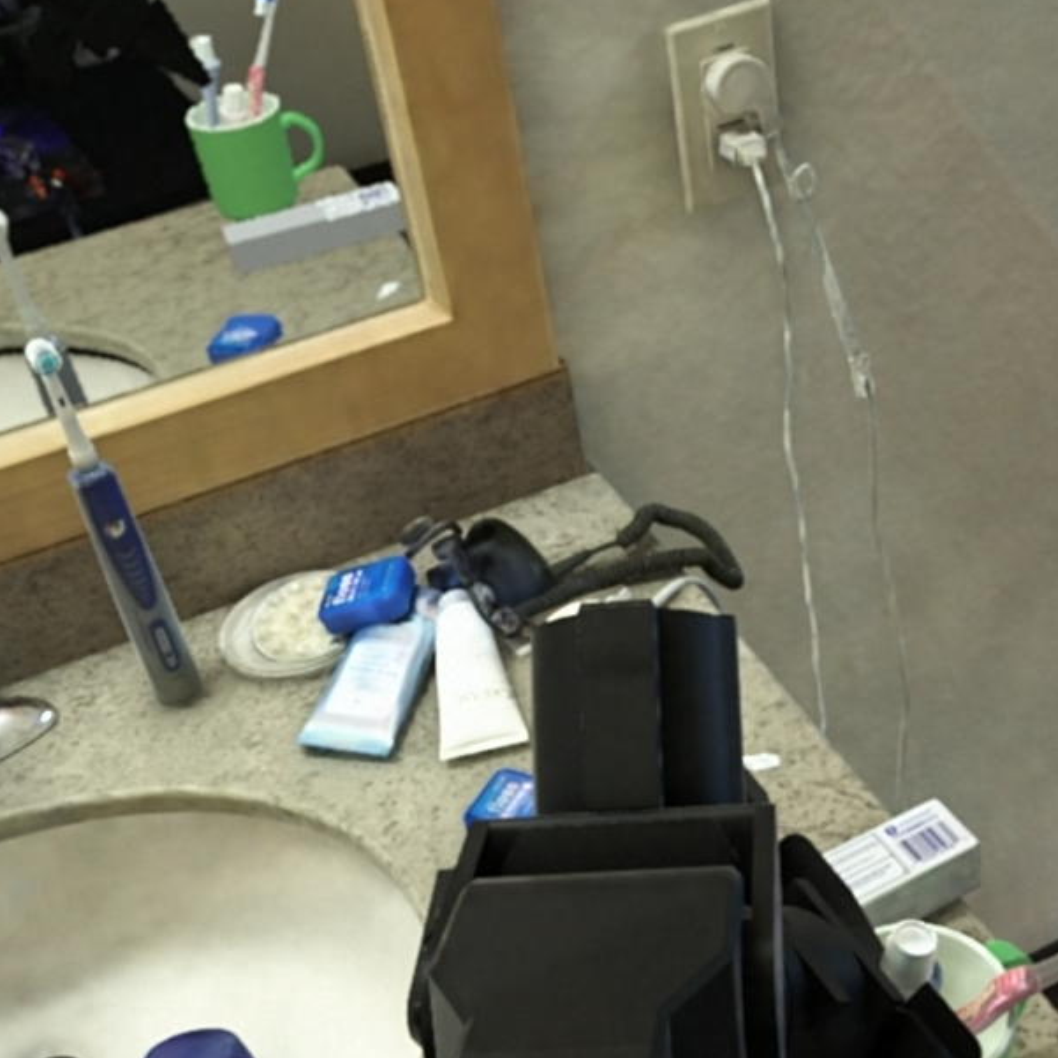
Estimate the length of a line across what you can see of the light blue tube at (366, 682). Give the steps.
Physical span ≈ 4.9 cm
Edges: (335, 670), (413, 702)
Span in pixels = √((413 - 335)² + (702 - 670)²) = 84 px
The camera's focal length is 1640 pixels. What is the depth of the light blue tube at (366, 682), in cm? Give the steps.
Distance from the camera = focal length × physical span / span in pixels = 1640 × 4.9 / 84 = 95.7 cm
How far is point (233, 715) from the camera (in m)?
0.903
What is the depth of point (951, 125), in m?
1.057
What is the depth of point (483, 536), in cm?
94.0
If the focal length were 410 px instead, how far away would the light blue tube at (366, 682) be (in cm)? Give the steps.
Distance from the camera = focal length × physical span / span in pixels = 410 × 4.9 / 84 = 23.9 cm
